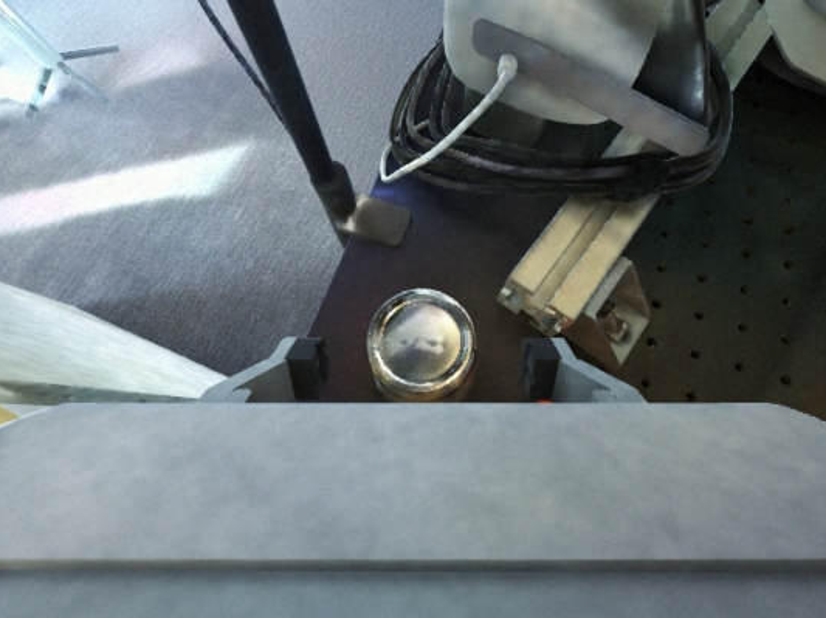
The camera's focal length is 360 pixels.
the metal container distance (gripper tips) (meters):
0.019
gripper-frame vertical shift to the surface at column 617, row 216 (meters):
0.035 up
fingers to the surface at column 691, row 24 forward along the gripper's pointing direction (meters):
0.036
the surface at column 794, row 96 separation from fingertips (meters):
0.349
